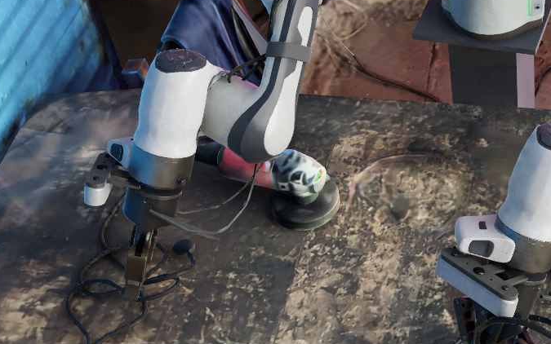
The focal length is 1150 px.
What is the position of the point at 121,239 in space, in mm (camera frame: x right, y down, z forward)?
(-253, 110, 1893)

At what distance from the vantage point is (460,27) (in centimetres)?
206.5

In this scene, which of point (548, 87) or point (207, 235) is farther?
point (548, 87)

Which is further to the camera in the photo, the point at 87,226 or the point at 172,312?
the point at 87,226

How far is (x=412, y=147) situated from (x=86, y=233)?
1.839ft

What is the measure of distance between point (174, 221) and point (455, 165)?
529 mm

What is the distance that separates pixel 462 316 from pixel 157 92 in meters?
0.504

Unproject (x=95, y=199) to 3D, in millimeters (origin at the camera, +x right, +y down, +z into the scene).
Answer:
(-243, 37, 1567)

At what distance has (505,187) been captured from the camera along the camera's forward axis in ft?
5.994

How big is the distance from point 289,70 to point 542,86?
1873mm

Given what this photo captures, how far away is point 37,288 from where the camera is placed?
185.1 cm

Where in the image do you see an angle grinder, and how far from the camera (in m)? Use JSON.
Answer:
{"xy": [299, 196], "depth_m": 1.822}

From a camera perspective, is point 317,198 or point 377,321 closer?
point 377,321

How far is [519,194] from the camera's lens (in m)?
1.408

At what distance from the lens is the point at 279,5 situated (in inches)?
60.63

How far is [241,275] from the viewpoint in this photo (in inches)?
70.72

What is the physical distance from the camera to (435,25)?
209.9 cm

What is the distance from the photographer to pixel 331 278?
69.34 inches
